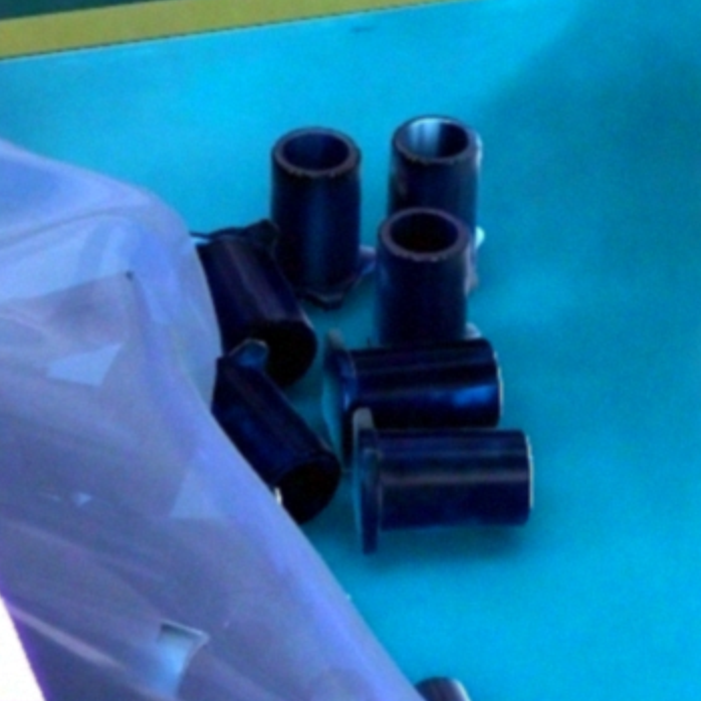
Query: What depth would a depth sensor at the camera report for the loose cap @ (497, 483)? I need it in mm. Just the number.
Result: 484
Query: What depth would a depth sensor at the camera report for the spot at (489, 384)? I need it in mm. Just the number.
Result: 506
Query: What depth would a depth sensor at the camera report for the spot at (585, 681)? I need it in mm. Just the number.
Result: 467
Query: What depth would a depth sensor at the camera report for the spot at (342, 547)? I need it in mm. Just the number.
Result: 493
Query: What depth would a depth sensor at the camera report for the spot at (561, 298)? I need it in mm. Just the number.
Result: 557
